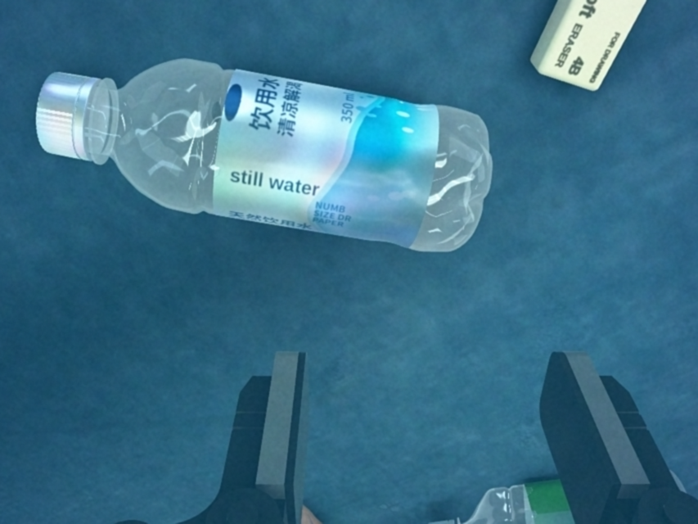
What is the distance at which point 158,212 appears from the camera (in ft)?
0.99

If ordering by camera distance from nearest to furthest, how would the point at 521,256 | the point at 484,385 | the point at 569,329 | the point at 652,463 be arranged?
the point at 652,463 < the point at 521,256 < the point at 569,329 < the point at 484,385

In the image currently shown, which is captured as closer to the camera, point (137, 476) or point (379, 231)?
point (379, 231)

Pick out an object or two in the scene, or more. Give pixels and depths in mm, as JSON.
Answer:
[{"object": "clear water bottle", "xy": [398, 169], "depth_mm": 231}]

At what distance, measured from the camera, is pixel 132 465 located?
0.40 meters

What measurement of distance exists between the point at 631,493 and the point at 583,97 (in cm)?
19.7

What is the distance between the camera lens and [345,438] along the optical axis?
1.277 feet

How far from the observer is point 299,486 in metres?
0.13

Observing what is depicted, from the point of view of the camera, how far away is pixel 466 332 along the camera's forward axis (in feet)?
1.12

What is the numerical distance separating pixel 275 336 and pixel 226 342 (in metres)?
0.03

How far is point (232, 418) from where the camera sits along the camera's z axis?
1.246 ft

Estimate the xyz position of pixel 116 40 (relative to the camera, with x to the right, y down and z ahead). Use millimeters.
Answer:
(-92, -88, 258)

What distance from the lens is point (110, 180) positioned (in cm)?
29.3

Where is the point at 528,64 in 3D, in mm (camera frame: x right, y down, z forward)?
(72, -80, 264)

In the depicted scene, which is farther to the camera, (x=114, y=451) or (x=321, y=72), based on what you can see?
(x=114, y=451)

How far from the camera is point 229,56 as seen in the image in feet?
0.86

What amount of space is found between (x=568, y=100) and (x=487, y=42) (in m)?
0.04

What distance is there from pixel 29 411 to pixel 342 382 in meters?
0.18
